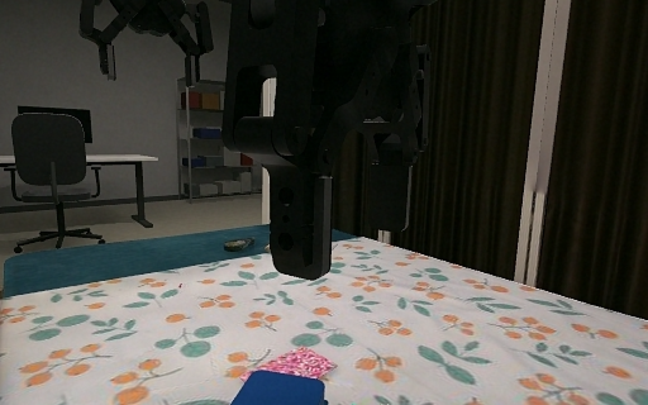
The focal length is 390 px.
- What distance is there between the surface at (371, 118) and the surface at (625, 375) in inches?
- 17 in.
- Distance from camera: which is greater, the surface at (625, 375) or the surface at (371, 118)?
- The surface at (625, 375).
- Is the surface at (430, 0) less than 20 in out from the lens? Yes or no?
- Yes.
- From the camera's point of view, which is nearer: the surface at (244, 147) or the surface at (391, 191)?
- The surface at (244, 147).
